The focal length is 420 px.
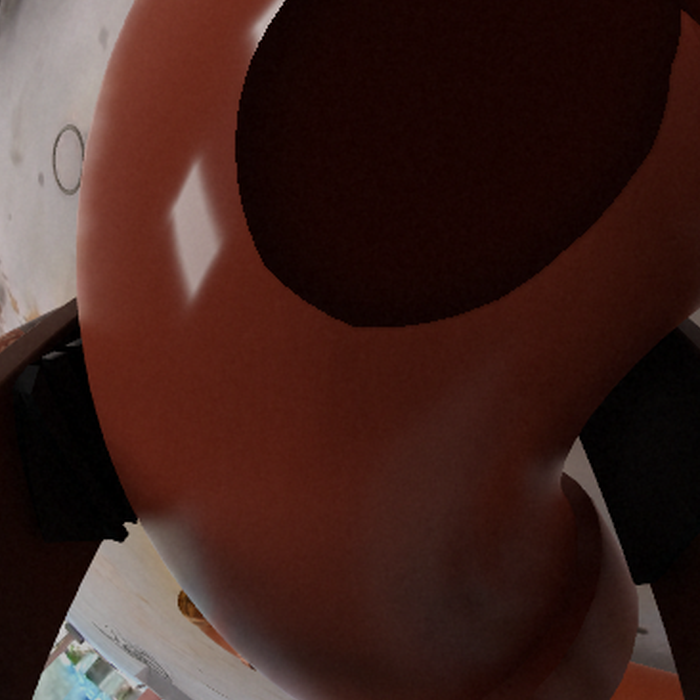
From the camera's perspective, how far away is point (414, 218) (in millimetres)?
19

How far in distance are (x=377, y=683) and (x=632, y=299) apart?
4.3 cm

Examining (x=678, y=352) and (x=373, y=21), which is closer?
(x=373, y=21)

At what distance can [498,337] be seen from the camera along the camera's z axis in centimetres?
1.8

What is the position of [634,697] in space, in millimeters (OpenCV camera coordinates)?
(200, 252, 181)

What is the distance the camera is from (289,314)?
1.8cm

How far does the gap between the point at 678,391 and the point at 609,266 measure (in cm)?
3.2

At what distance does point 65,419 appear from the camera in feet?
0.128

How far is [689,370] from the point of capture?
3.4 cm

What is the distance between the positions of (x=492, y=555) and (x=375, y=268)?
0.089ft

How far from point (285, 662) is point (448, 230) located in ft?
0.143

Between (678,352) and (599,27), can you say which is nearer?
(599,27)

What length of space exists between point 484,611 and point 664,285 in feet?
0.113

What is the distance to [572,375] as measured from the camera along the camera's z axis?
0.069 feet

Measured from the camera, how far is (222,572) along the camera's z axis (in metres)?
0.030

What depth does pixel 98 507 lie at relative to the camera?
4.2cm

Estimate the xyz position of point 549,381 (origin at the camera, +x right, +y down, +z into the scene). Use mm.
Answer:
(11, 2, 21)

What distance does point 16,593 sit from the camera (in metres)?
0.029

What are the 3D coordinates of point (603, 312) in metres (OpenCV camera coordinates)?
(0.012, -0.002, 0.018)

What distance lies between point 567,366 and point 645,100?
0.047 ft
